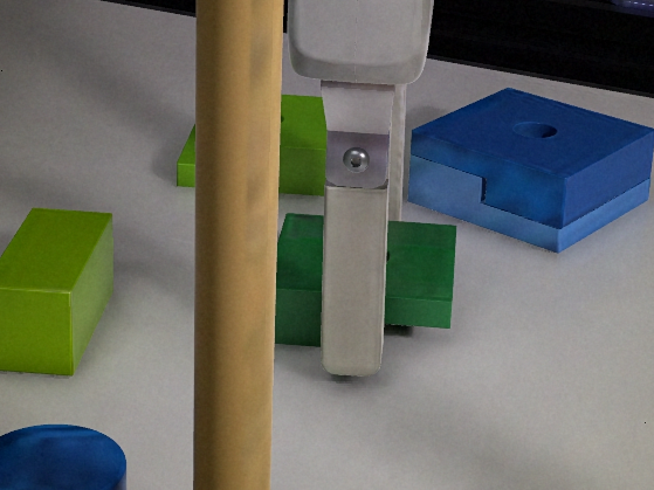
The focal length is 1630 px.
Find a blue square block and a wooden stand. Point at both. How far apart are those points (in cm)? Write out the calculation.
Blue square block: at (557, 164), depth ≈ 59.9 cm
Wooden stand: at (233, 111), depth ≈ 25.4 cm
Difference in the image plane ≈ 9.1 cm
Depth difference = 59.9 - 25.4 = 34.5 cm
Total distance = √(difference in the image plane² + depth difference²) = √(9.1² + 34.5²) = 35.7 cm
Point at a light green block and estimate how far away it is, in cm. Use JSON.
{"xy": [31, 296], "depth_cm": 49.0}
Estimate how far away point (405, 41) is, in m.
0.410
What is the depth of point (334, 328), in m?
0.492
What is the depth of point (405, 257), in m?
0.543
